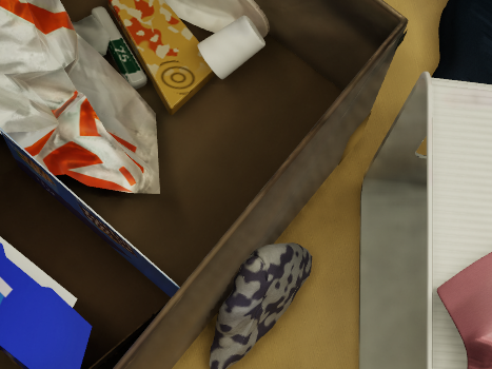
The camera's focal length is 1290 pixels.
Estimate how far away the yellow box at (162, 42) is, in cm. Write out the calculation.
True size ≈ 5.6 cm
Edge pixels: (137, 56), (188, 28)
Apparent size = sqrt((188 - 137)^2 + (56 - 28)^2) = 58 px
Distance = focal length * true size / apparent size = 1290 * 5.6 / 58 = 124.6 cm
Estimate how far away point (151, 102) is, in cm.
124.2
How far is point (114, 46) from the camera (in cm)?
123.4
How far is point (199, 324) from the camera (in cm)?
122.7
